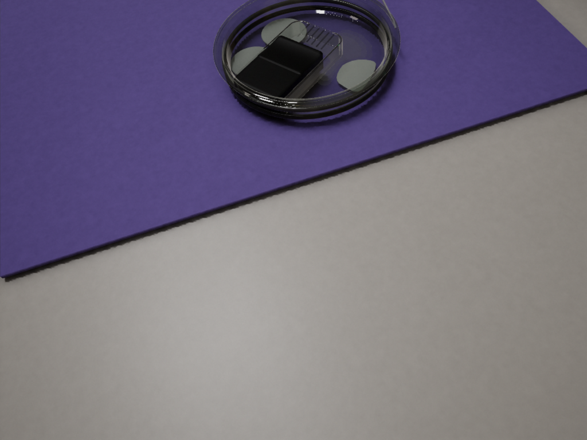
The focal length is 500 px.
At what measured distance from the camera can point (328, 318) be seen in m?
0.17

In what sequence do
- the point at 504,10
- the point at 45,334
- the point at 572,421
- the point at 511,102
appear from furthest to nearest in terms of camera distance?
the point at 504,10
the point at 511,102
the point at 45,334
the point at 572,421

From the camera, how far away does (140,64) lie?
0.801ft

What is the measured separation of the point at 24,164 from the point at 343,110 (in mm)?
138

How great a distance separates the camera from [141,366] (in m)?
0.17

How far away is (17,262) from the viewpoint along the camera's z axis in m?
0.19

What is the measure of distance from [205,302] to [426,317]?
7.5 centimetres

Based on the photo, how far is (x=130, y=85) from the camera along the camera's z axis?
0.24 meters

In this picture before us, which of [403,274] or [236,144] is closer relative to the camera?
[403,274]

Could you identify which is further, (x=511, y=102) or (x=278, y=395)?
(x=511, y=102)

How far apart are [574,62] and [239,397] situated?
196mm

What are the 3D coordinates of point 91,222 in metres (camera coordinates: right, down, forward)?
(-0.078, 0.001, 0.195)

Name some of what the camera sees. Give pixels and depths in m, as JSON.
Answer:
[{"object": "clear mug lid", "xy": [289, 71], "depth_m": 0.214}]

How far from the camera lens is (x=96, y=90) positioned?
23.6 centimetres

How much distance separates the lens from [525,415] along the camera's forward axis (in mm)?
147

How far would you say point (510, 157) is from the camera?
0.20 m

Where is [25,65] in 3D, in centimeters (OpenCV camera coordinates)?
(-13.4, -7.7, 25.1)

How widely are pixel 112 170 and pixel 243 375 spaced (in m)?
0.10
